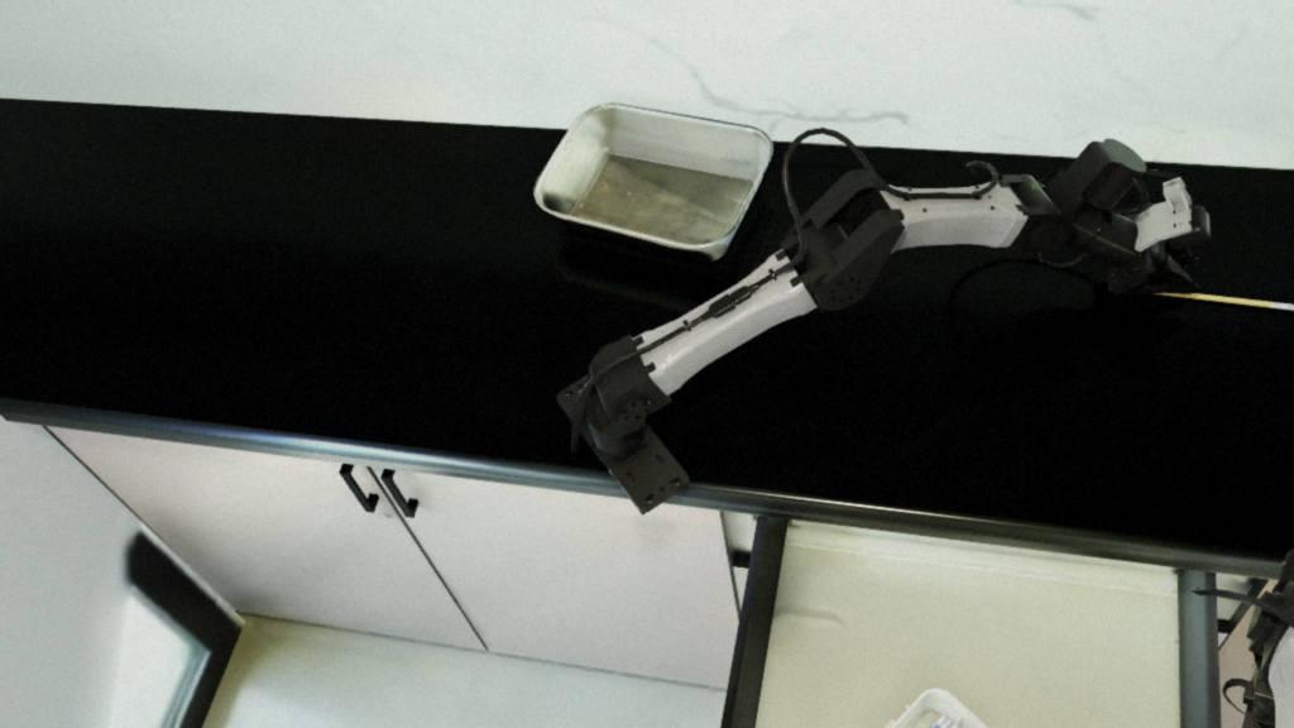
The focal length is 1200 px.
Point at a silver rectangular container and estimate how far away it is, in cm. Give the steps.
Location: (628, 147)
Edge pixels: (554, 151), (751, 199)
Span in the image = sqrt((751 - 554)^2 + (199 - 151)^2) = 203 px
Physical span ≈ 27.9 cm
Distance from the camera = focal length * physical span / span in the image = 1200 * 27.9 / 203 = 164.9 cm
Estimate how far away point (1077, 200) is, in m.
1.35
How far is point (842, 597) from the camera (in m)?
1.52
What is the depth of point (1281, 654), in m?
0.87
